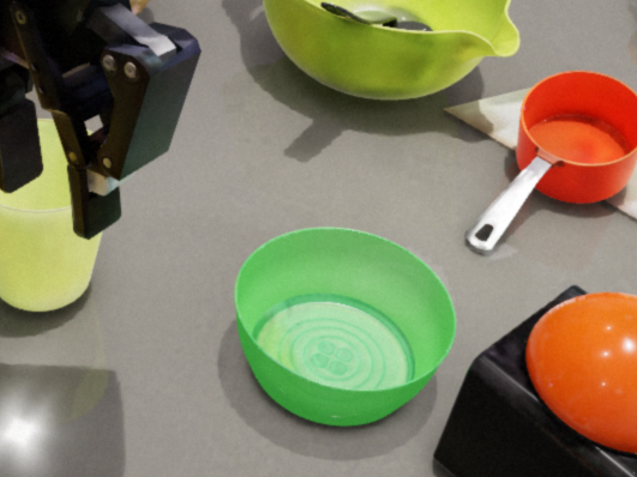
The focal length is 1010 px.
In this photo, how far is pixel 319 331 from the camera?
0.582 metres

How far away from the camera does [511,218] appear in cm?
66.3

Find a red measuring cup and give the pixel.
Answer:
(584,145)

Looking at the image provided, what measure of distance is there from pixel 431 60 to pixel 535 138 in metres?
0.106

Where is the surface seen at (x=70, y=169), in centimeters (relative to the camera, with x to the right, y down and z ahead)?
(-9.7, -2.7, 39.7)

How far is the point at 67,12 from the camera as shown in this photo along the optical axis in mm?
351

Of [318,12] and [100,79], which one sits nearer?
[100,79]

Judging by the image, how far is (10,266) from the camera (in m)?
0.532

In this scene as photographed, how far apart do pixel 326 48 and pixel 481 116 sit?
5.78 inches

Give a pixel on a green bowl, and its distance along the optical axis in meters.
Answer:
(354, 328), 0.588 meters

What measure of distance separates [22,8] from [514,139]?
1.571ft

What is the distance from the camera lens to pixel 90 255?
1.809 feet

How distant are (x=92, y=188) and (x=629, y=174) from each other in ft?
1.419

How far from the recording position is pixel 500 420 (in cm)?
48.1

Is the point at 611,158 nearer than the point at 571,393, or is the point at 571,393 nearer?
the point at 571,393

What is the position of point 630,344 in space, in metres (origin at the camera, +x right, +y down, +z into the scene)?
(0.138, 0.047, 0.449)

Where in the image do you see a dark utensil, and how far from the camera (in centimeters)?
(370, 16), 68.9 centimeters

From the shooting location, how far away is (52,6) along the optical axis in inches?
13.92

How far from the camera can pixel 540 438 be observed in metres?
0.467

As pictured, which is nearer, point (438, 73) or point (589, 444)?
point (589, 444)
